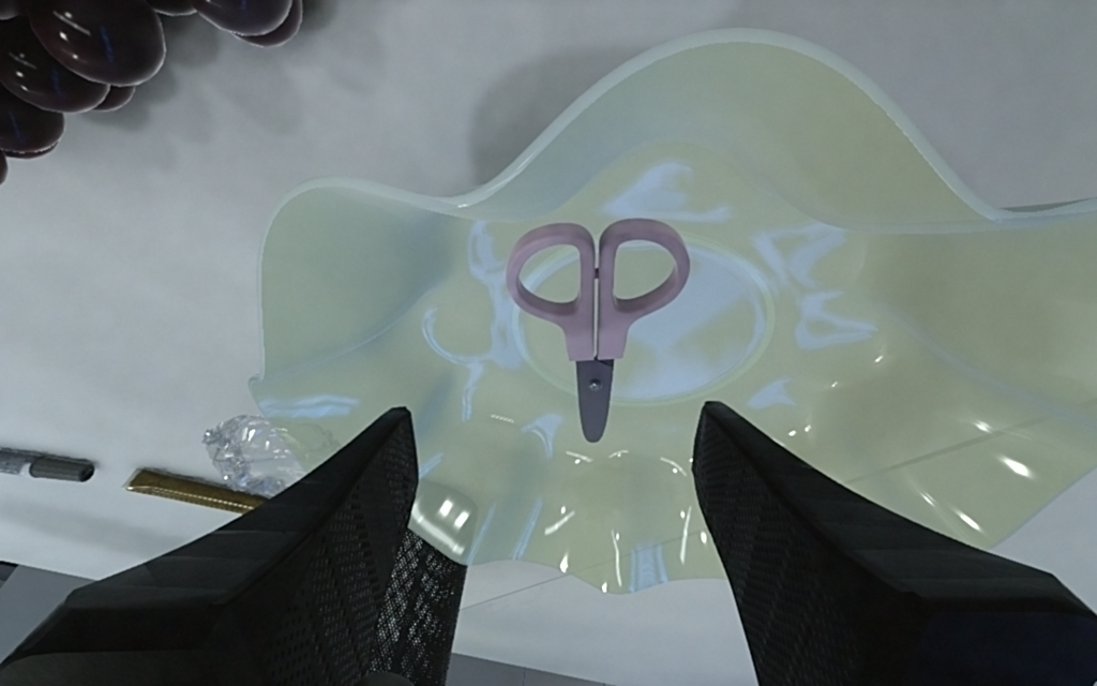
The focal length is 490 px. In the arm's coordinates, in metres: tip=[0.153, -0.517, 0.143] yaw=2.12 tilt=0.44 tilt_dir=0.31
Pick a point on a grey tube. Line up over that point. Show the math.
Grey tube: at (10, 460)
Where the gripper would land: (570, 280)
Gap right in the picture ≈ -0.364 m
Gap up in the picture ≈ -0.179 m
Picture right, in the arm's axes = (cos(yaw), sin(yaw)) = (cos(2.12), sin(2.12)) = (-0.522, 0.853)
Picture up, in the arm's axes = (-sin(yaw), cos(yaw)) = (-0.853, -0.522)
Move = gap right × picture right + gap up × picture up = -0.364 × (-0.522, 0.853) + (-0.179) × (-0.853, -0.522) = (0.343, -0.217) m
New position = tip + move = (0.153, -0.517) + (0.343, -0.217) = (0.496, -0.734) m
Distance to move = √(0.343² + (-0.217)²) = 0.406 m
Lined up already (within 0.02 m)? 0.406 ≥ 0.02, so no
